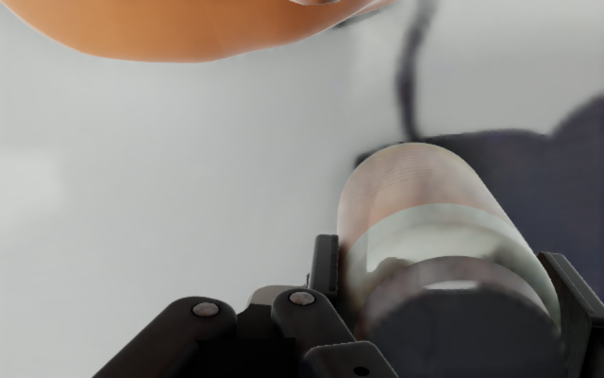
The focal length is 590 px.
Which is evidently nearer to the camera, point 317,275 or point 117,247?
point 317,275

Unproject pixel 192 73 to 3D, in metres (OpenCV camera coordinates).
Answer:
(-0.037, -0.039, 0.200)

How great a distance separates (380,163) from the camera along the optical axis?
0.18 metres

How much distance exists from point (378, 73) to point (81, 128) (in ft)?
0.35

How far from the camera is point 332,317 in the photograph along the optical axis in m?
0.11

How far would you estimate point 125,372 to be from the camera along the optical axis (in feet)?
0.31

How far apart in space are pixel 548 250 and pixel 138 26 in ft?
0.52

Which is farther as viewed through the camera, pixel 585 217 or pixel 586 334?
pixel 585 217

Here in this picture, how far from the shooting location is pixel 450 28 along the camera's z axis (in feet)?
0.62

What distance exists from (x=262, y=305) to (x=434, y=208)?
4.5 cm

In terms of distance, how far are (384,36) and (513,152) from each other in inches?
2.32

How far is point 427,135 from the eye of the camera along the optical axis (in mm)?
201

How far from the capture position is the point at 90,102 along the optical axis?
0.21 meters

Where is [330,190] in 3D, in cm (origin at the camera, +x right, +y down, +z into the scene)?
(1.0, 0.1, 21.0)

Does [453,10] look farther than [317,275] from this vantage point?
Yes

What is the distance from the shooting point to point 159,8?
131 millimetres

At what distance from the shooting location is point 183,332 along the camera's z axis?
106mm

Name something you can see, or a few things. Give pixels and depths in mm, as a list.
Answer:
- bottle (439,213): 133 mm
